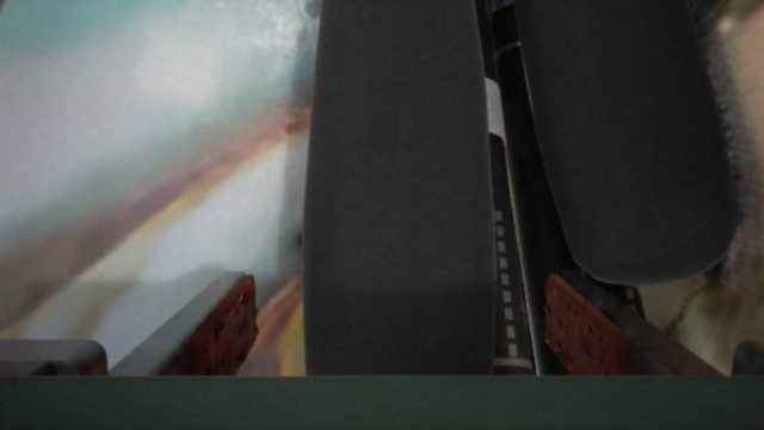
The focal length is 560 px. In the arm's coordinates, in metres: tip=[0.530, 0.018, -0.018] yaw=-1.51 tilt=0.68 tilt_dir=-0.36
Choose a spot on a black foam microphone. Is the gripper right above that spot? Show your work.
Black foam microphone: pixel (612, 164)
Going straight down, the gripper lands at: (353, 343)
Offset right in the image ≈ 0.057 m
Offset up in the image ≈ 0.041 m
Image right, in the arm's axes = (cos(yaw), sin(yaw)) = (cos(-1.51), sin(-1.51)) = (0.061, -0.998)
Image up, in the arm's axes = (-sin(yaw), cos(yaw)) = (0.998, 0.061)
Move = offset right × image right + offset up × image up = 0.057 × (0.061, -0.998) + 0.041 × (0.998, 0.061) = (0.044, -0.054) m
Target = tip + move = (0.530, 0.018) + (0.044, -0.054) = (0.574, -0.036) m
Distance to move = √(0.044² + (-0.054)²) = 0.070 m
Lined up (within 0.02 m)? 0.070 ≥ 0.02, so no
